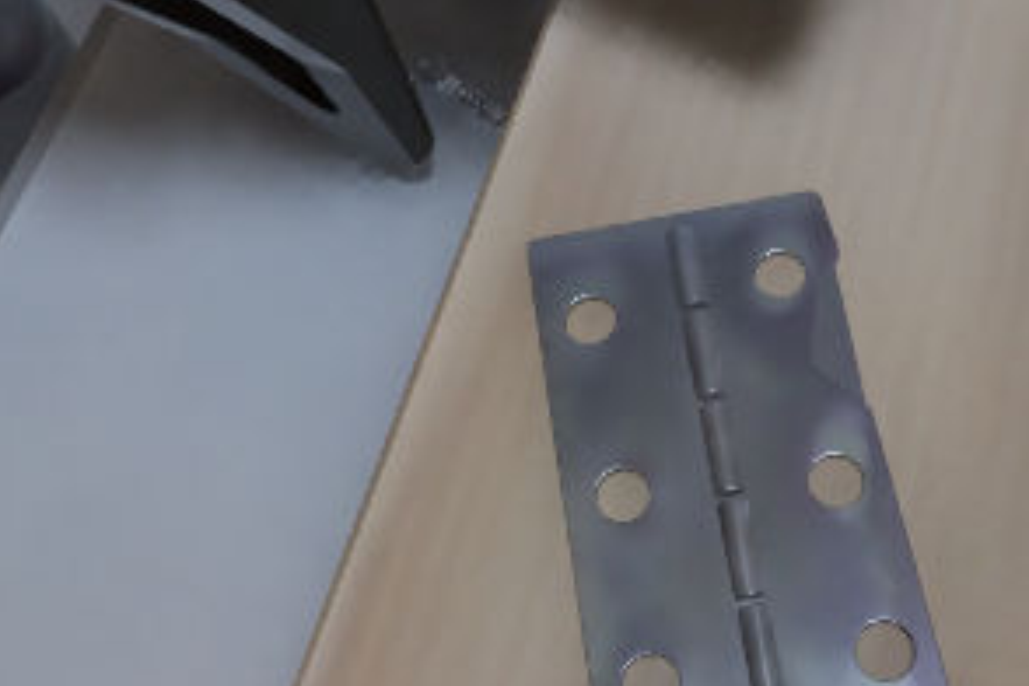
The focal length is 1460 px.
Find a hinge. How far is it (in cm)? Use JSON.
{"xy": [701, 442], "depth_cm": 14.7}
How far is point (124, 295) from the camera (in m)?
0.232
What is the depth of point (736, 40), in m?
0.172
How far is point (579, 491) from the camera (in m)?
0.145
